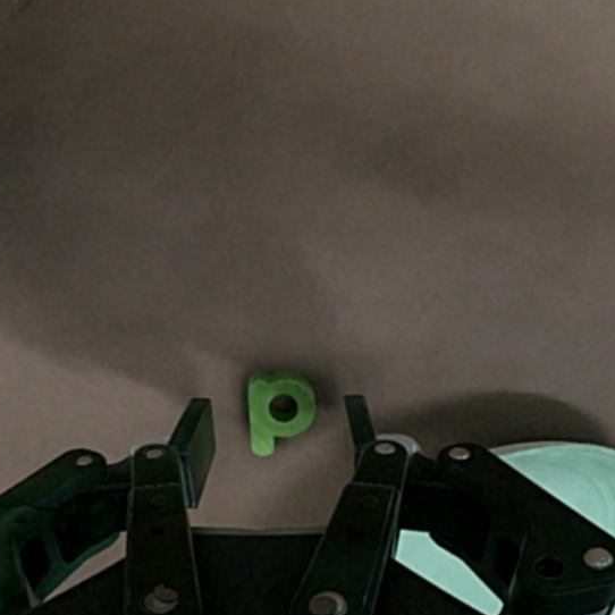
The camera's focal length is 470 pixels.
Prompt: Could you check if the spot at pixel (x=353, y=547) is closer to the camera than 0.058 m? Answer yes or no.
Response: no

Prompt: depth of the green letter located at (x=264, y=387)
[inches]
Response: about 6.6 in

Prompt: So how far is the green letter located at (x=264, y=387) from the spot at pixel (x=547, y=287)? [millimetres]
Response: about 115 mm

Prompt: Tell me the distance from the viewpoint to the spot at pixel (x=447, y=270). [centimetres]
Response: about 16.7 cm

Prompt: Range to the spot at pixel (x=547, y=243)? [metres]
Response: about 0.166 m

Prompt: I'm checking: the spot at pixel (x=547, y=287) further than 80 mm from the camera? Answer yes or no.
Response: yes

